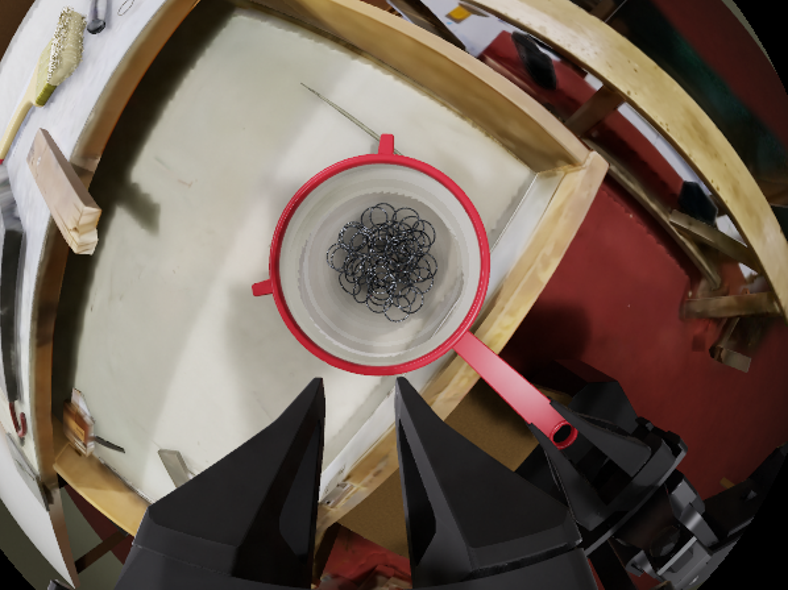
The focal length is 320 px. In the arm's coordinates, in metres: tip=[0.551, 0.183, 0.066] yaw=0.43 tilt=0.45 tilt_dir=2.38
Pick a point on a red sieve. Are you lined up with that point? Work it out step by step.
Red sieve: pixel (455, 244)
Going straight down, the gripper lands at: (389, 335)
Gap right in the image ≈ 0.045 m
Gap up in the image ≈ 0.061 m
Image right, in the arm's axes = (cos(yaw), sin(yaw)) = (cos(0.43), sin(0.43)) = (0.909, 0.417)
Image up, in the arm's axes = (-sin(yaw), cos(yaw)) = (-0.417, 0.909)
Move = gap right · image right + gap up · image up = 0.045 · (0.909, 0.417) + 0.061 · (-0.417, 0.909) = (0.015, 0.074) m
Target = tip + move = (0.551, 0.183) + (0.015, 0.074) = (0.566, 0.257) m
Length of the move = √(0.015² + 0.074²) = 0.076 m
Lined up (within 0.02 m)? 0.076 ≥ 0.02, so no
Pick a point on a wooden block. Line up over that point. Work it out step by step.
Wooden block: pixel (79, 236)
Going straight down, the gripper lands at: (389, 335)
Gap right in the image ≈ -0.152 m
Gap up in the image ≈ 0.062 m
Image right, in the arm's axes = (cos(yaw), sin(yaw)) = (cos(0.43), sin(0.43)) = (0.909, 0.417)
Image up, in the arm's axes = (-sin(yaw), cos(yaw)) = (-0.417, 0.909)
Move = gap right · image right + gap up · image up = -0.152 · (0.909, 0.417) + 0.062 · (-0.417, 0.909) = (-0.164, -0.007) m
Target = tip + move = (0.551, 0.183) + (-0.164, -0.007) = (0.387, 0.176) m
Length of the move = √((-0.164)² + (-0.007)²) = 0.164 m
Lined up already (within 0.02 m)? 0.164 ≥ 0.02, so no
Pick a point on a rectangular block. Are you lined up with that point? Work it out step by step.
Rectangular block: pixel (171, 464)
Going straight down, the gripper lands at: (389, 335)
Gap right in the image ≈ -0.247 m
Gap up in the image ≈ -0.176 m
Image right, in the arm's axes = (cos(yaw), sin(yaw)) = (cos(0.43), sin(0.43)) = (0.909, 0.417)
Image up, in the arm's axes = (-sin(yaw), cos(yaw)) = (-0.417, 0.909)
Move = gap right · image right + gap up · image up = -0.247 · (0.909, 0.417) + (-0.176) · (-0.417, 0.909) = (-0.151, -0.263) m
Target = tip + move = (0.551, 0.183) + (-0.151, -0.263) = (0.400, -0.080) m
Length of the move = √((-0.151)² + (-0.263)²) = 0.303 m
Lined up (within 0.02 m)? 0.303 ≥ 0.02, so no
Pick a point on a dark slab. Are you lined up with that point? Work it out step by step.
Dark slab: pixel (12, 223)
Going straight down, the gripper lands at: (389, 335)
Gap right in the image ≈ -0.291 m
Gap up in the image ≈ 0.085 m
Image right, in the arm's axes = (cos(yaw), sin(yaw)) = (cos(0.43), sin(0.43)) = (0.909, 0.417)
Image up, in the arm's axes = (-sin(yaw), cos(yaw)) = (-0.417, 0.909)
Move = gap right · image right + gap up · image up = -0.291 · (0.909, 0.417) + 0.085 · (-0.417, 0.909) = (-0.300, -0.044) m
Target = tip + move = (0.551, 0.183) + (-0.300, -0.044) = (0.251, 0.139) m
Length of the move = √((-0.300)² + (-0.044)²) = 0.303 m
Lined up (within 0.02 m)? 0.303 ≥ 0.02, so no
